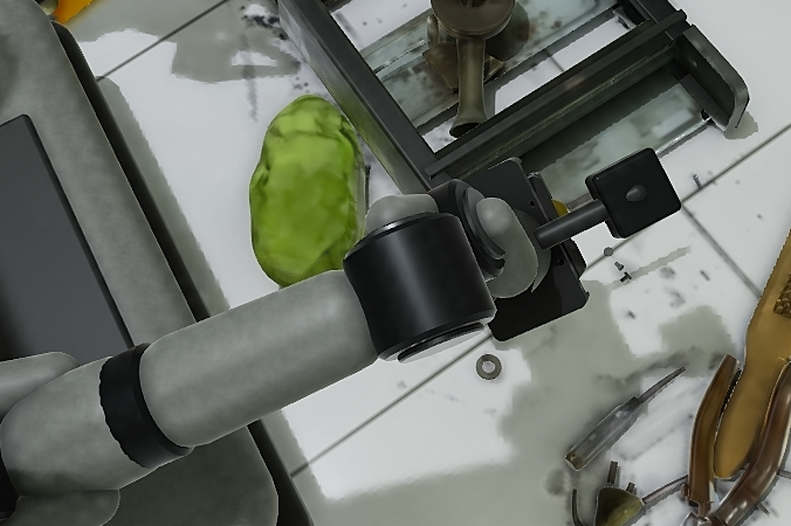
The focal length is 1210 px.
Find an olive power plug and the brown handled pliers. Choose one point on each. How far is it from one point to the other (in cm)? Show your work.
Olive power plug: pixel (613, 516), depth ≈ 87.8 cm
Brown handled pliers: pixel (700, 451), depth ≈ 89.2 cm
Offset across the image ≈ 8.0 cm
Depth offset = 89.2 − 87.8 = 1.4 cm
Distance = √(offset across the image² + depth offset²) = √(8.0² + 1.4²) = 8.1 cm
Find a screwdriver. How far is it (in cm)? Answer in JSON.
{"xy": [583, 456], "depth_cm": 90.4}
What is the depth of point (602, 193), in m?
0.706
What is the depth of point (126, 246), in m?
0.807
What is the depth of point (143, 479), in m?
0.737
